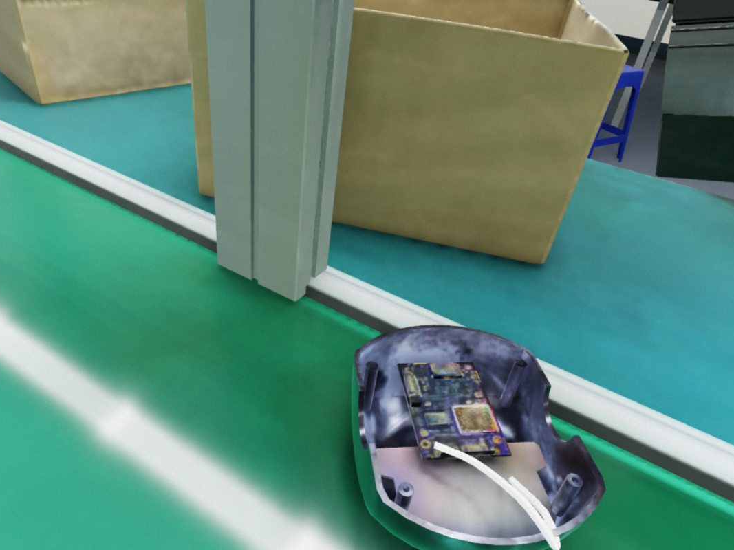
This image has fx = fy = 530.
Out of point 177,156 and point 655,372, which one is the farther away? Point 177,156
camera to point 624,278 distance pls 400 millimeters
Roughly how much farther back than point 34,419 is point 426,127? 111 millimeters
